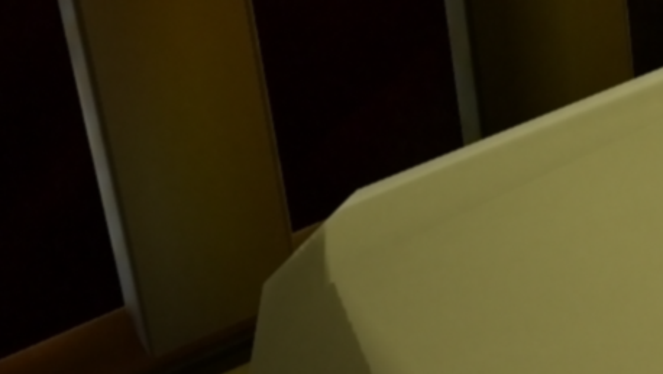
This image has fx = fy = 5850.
- what depth is the point at (298, 228) at
- The depth of the point at (298, 228) is 2.09 m.
- Estimate the distance that separates the point at (133, 68) and the point at (73, 276).
- From the point at (133, 68) to the point at (73, 276) it is 0.89 m.
- I want to know how far the point at (73, 276) is from the camera.
- The z-distance from the camera to the point at (73, 276) is 2.05 m.
- quick q: the point at (662, 139) farther from cam than the point at (5, 364)? Answer yes or no.
- No.
- How far back from the lens is the point at (133, 68)?
- The point at (133, 68) has a depth from the camera of 1.16 m.
